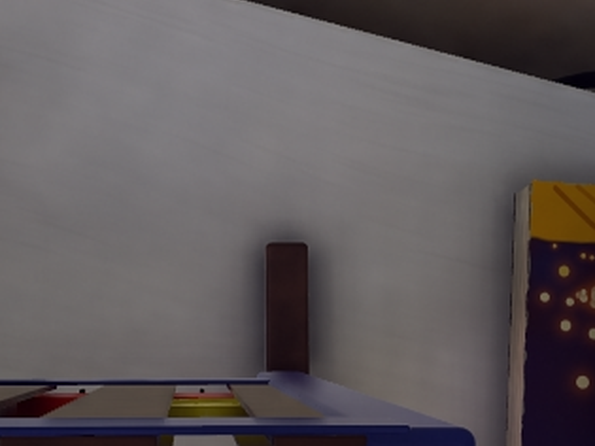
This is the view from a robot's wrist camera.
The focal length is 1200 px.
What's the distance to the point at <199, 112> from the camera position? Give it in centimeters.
Maybe 40.5 centimeters.
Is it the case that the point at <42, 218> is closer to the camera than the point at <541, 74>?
Yes
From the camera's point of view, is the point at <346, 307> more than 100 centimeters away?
No
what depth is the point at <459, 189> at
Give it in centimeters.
Estimated at 41.0 centimeters.
